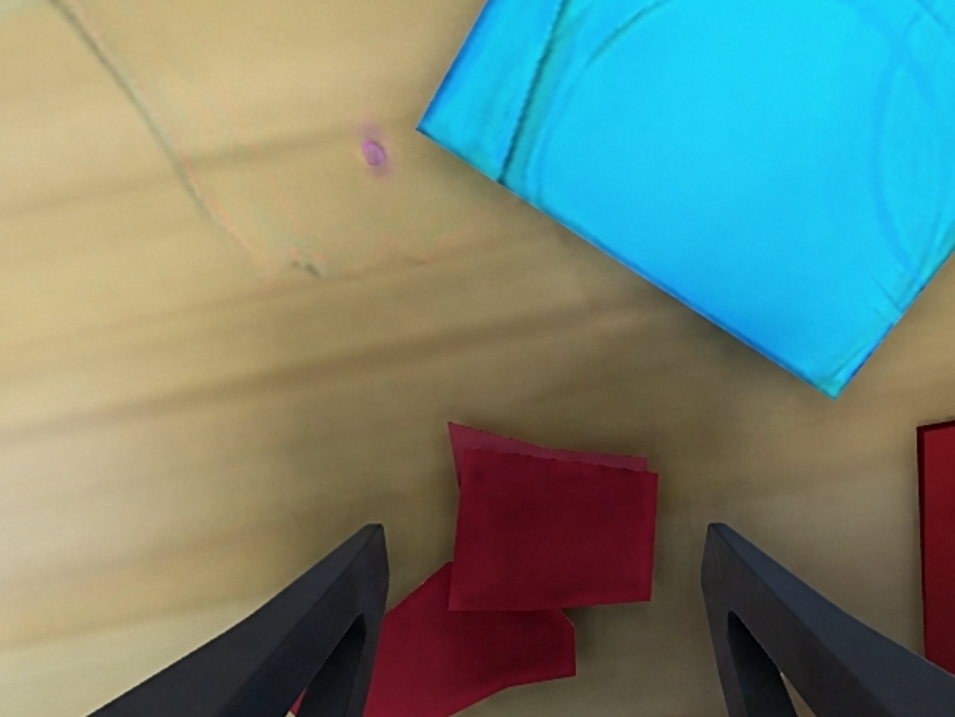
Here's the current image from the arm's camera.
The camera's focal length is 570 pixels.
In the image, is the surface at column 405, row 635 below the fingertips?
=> Yes.
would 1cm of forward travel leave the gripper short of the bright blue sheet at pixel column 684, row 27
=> yes
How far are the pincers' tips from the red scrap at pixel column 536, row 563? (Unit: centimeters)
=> Distance from the claw tips to the red scrap at pixel column 536, row 563 is estimated at 1.3cm.
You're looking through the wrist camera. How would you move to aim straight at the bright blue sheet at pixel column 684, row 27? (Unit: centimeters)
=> To aim the arm at the bright blue sheet at pixel column 684, row 27, jog it 2.3cm to the right and 8.8cm up.
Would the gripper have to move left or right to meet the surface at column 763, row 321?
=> Aligning the TCP with the surface at column 763, row 321 requires a shift to the right.
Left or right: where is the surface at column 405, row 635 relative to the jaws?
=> The side of the gripper that the surface at column 405, row 635 is on is the left.
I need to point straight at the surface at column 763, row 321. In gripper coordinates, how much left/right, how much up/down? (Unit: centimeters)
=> To line the gripper up with the surface at column 763, row 321 in its own frame, it should move 4.0cm to the right and 4.0cm up.
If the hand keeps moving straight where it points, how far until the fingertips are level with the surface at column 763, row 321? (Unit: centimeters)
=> The approach depth from the fingertips to the surface at column 763, row 321 is about 1.4cm.
